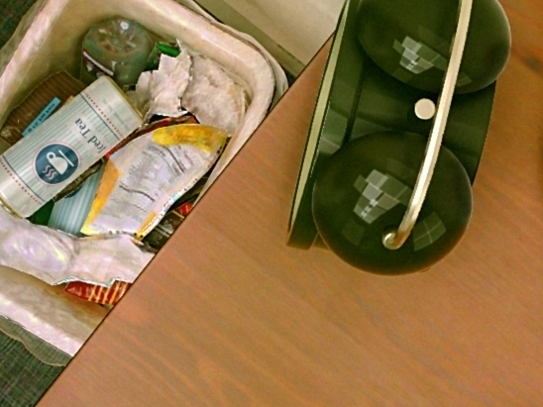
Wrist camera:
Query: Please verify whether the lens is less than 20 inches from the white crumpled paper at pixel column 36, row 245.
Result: no
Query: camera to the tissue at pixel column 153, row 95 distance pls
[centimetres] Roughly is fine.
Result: 74
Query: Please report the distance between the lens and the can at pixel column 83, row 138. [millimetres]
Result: 678
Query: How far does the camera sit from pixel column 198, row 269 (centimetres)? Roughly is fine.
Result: 33
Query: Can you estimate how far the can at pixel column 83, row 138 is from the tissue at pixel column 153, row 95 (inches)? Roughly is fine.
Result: 4
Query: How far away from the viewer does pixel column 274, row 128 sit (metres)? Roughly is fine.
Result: 0.33
